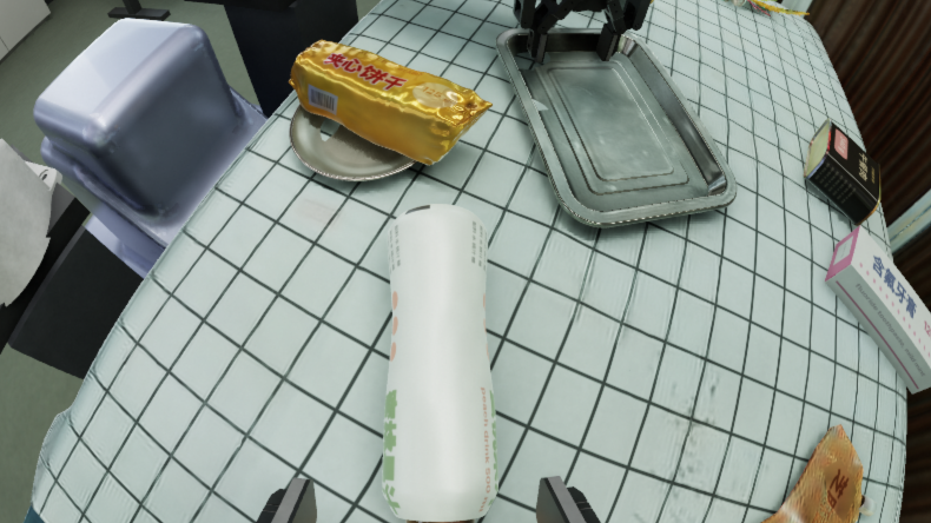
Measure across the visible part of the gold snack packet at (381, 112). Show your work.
Physical size ≈ 6.5 cm
Endpoints: (370, 141), (400, 64)
Size in the image = √((400 − 370)² + (141 − 64)²) = 83 px
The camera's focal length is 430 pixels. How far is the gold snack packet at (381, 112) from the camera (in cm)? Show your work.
Distance from the camera = focal length × physical size ÷ size in the image = 430 × 6.5 ÷ 83 = 33.7 cm
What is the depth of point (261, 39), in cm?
56.7
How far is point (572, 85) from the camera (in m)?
0.393
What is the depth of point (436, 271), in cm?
23.1
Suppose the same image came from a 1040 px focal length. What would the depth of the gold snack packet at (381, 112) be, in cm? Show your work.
Distance from the camera = focal length × physical size ÷ size in the image = 1040 × 6.5 ÷ 83 = 81.4 cm
